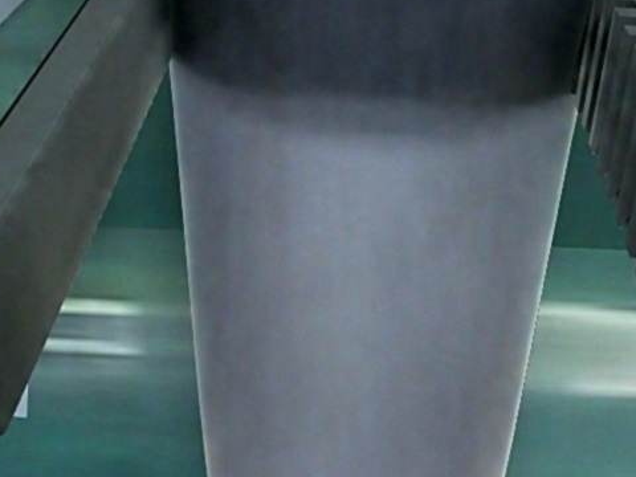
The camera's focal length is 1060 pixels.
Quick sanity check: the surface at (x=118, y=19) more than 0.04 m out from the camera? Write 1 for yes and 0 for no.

1

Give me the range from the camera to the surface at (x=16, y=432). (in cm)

Its depth is about 18.9 cm.

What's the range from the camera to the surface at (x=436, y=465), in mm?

Approximately 124 mm.

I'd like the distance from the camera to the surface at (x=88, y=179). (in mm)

The depth is 71 mm.

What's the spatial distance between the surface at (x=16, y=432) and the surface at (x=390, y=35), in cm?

Somewhere around 13.0 cm.

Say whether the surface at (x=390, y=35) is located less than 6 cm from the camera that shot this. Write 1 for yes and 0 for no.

0

